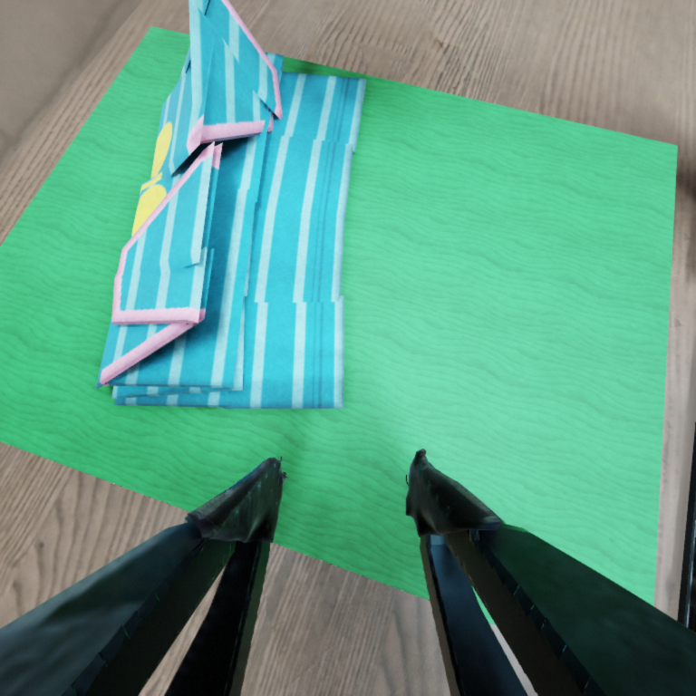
<question>depth check: the point at (354,455) vs the point at (261,612), which is farther</question>
<answer>the point at (261,612)</answer>
<question>depth check: the point at (439,459) vs the striped garment seen at (253,184), which is farther</question>
<answer>the striped garment seen at (253,184)</answer>
<question>depth check: the point at (446,450) vs the point at (686,362), which is farther</question>
<answer>the point at (686,362)</answer>
<question>depth check: the point at (640,468) vs the point at (484,155), which is farther</question>
<answer>the point at (484,155)</answer>
